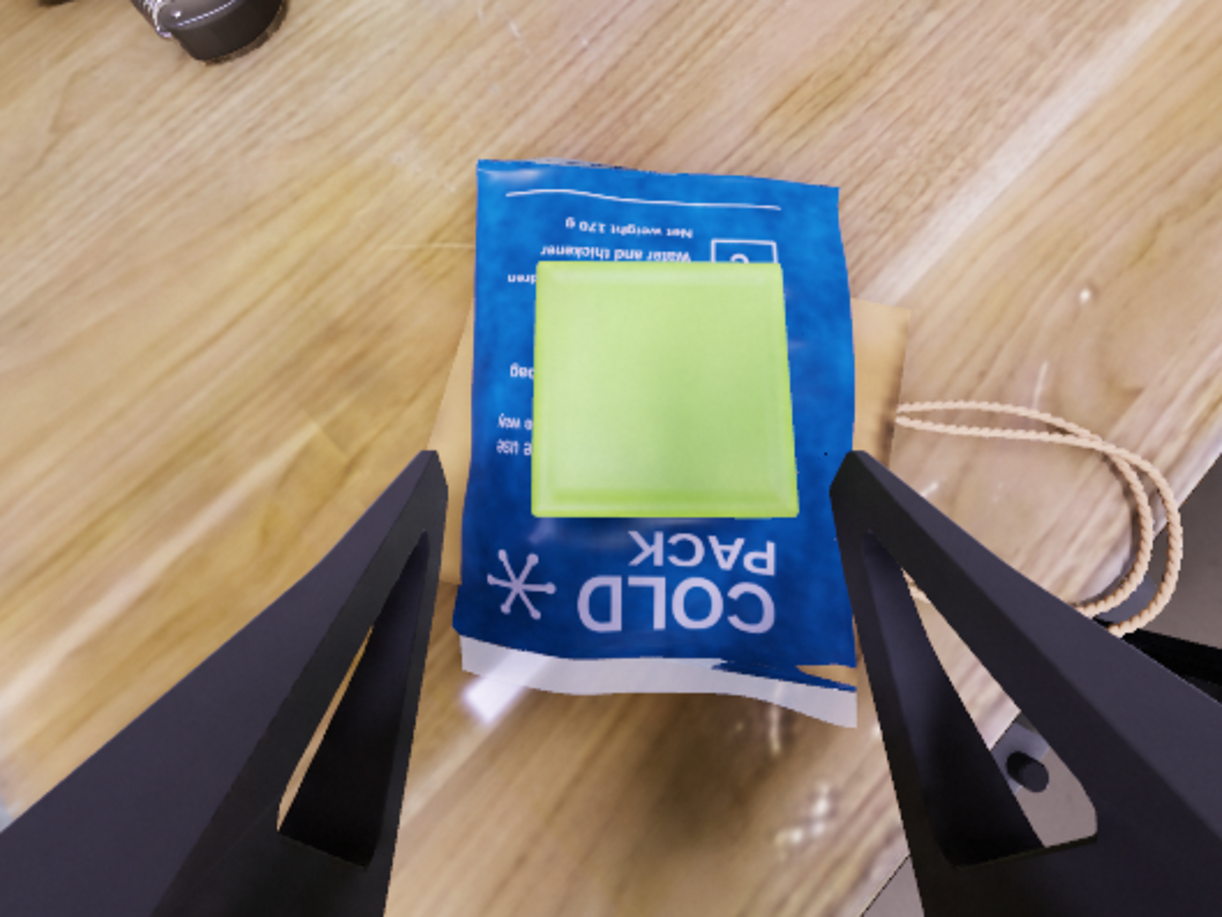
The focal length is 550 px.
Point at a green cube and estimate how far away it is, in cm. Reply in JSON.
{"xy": [645, 368], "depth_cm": 11.6}
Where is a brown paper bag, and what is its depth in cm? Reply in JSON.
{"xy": [872, 317], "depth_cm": 18.3}
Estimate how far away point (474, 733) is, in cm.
16.6
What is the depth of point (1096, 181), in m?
0.202
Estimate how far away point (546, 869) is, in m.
0.159
